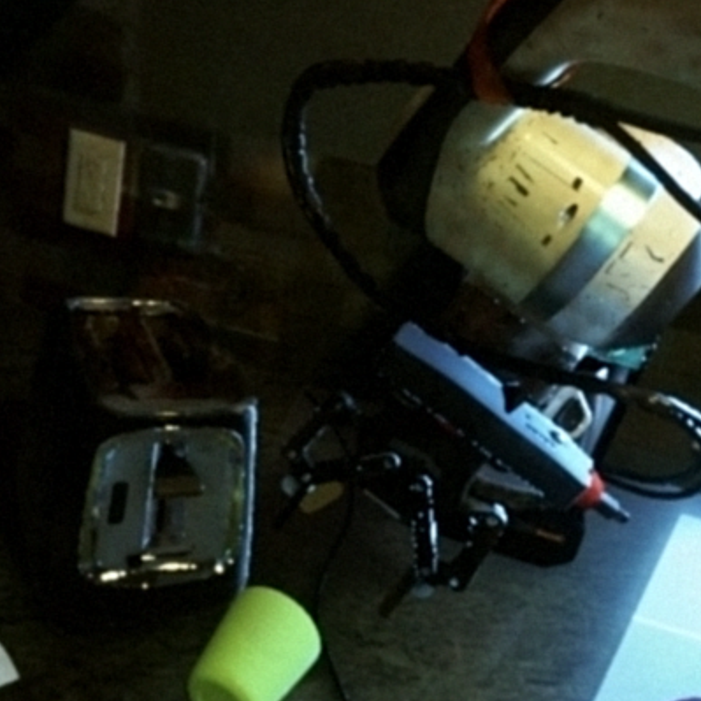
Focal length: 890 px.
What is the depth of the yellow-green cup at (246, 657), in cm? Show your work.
Physical size ≈ 6.6 cm
Edges: (215, 630), (286, 691)
Apparent size = √((286 - 215)² + (691 - 630)²) = 94 px
Depth = focal length · physical size / apparent size = 890 · 6.6 / 94 = 62.5 cm
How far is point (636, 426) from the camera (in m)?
1.038
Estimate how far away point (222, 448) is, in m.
0.689
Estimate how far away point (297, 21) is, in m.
0.975
